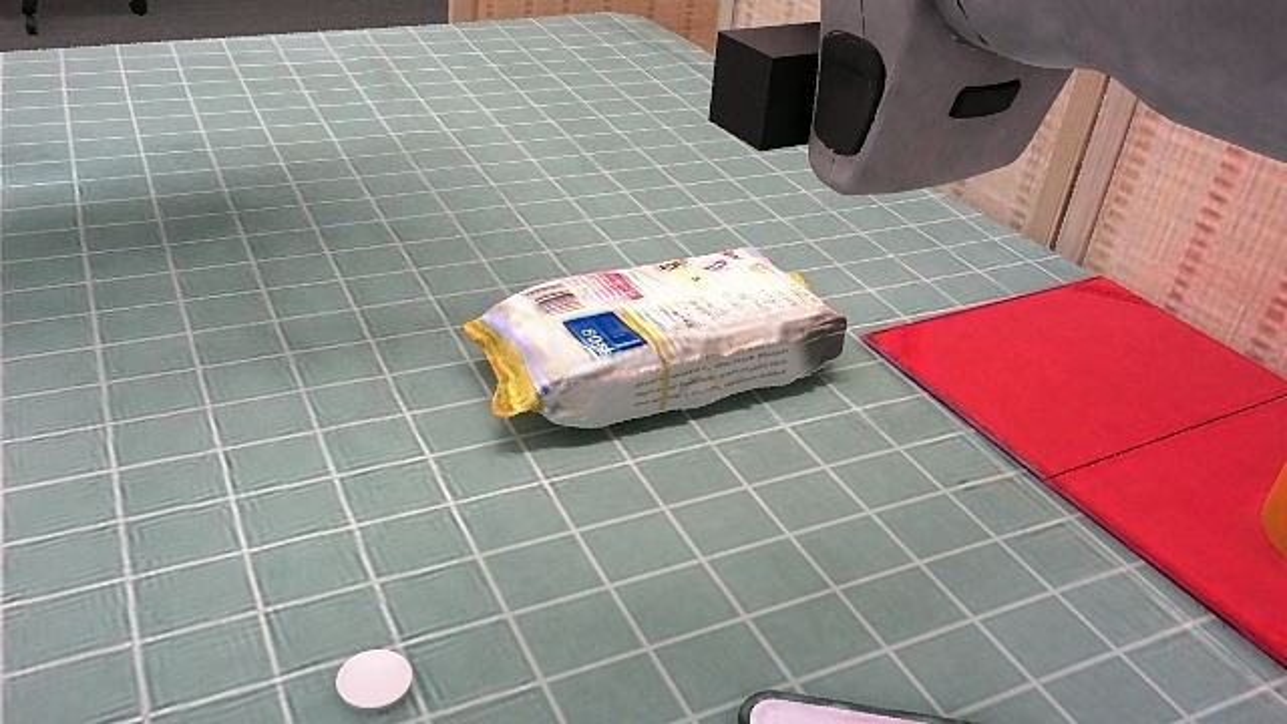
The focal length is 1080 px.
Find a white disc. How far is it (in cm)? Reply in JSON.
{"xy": [383, 688], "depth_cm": 41.6}
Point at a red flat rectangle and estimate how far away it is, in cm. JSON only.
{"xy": [1016, 375], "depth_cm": 65.1}
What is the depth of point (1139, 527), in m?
0.537
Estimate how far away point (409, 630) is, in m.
0.446
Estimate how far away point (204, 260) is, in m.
0.692
